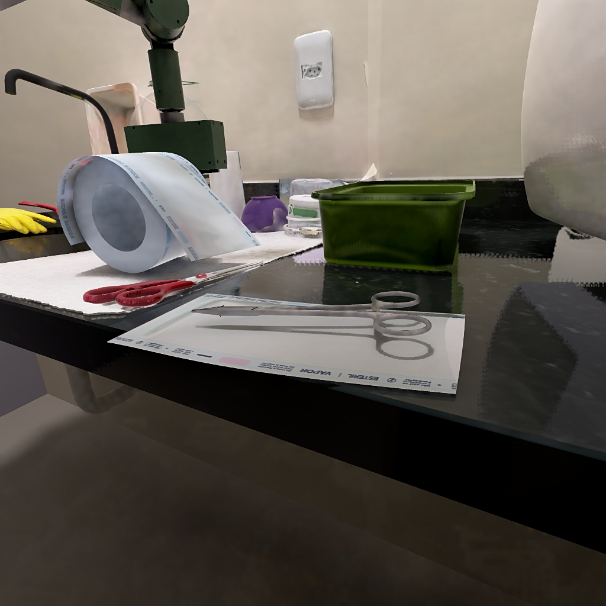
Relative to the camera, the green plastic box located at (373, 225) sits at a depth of 14 in.
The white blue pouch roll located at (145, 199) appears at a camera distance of 16 in.
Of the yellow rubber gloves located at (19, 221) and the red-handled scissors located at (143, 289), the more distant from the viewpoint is the yellow rubber gloves.
